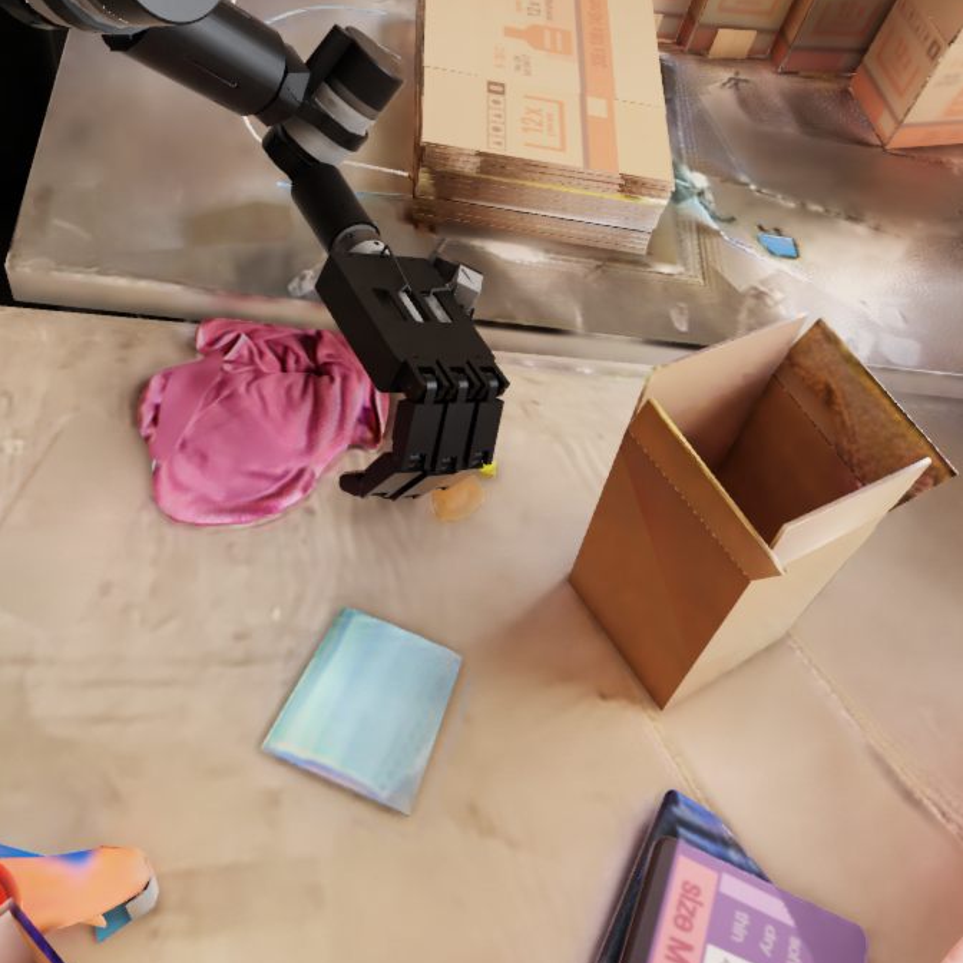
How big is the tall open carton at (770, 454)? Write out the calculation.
True span ≈ 31.5 cm
Edge pixels: (590, 611), (869, 370)
Apparent span = √((869 − 590)² + (611 − 370)²) = 369 px
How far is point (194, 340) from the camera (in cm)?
104.5
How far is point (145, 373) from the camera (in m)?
1.016
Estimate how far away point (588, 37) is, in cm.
117.1
